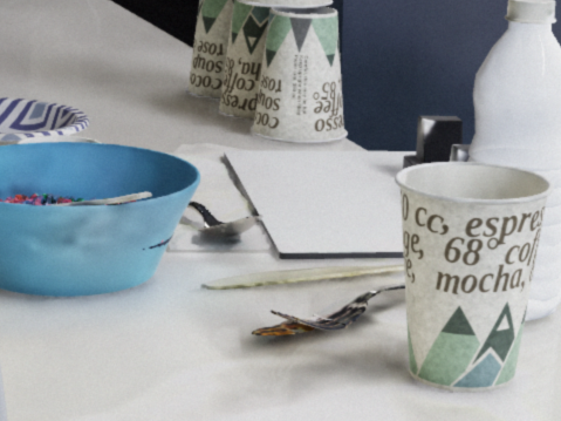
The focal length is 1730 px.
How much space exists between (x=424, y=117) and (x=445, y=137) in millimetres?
24

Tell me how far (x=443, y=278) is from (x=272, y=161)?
52.4 cm

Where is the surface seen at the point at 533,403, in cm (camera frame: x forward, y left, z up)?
(95.0, -13.9, -10.7)

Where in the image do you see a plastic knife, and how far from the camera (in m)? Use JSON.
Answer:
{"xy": [221, 285], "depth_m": 1.130}

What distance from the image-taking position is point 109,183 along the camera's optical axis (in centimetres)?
122.0

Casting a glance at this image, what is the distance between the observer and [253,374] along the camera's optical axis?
0.98 m

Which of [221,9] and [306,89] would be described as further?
[221,9]

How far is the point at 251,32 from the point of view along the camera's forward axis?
163.5 centimetres

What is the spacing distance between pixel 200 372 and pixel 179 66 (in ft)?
3.14

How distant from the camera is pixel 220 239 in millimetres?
1238

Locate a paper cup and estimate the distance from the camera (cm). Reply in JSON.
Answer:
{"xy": [499, 218], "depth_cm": 92.7}

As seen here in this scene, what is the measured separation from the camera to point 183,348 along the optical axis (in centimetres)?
102.0

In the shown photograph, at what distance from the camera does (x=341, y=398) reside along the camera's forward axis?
0.95 metres

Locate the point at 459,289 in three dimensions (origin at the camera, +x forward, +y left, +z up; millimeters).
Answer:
(941, -98, -43)

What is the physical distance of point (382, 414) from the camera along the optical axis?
3.045ft

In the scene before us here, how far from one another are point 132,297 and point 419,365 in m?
0.22

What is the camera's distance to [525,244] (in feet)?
3.09
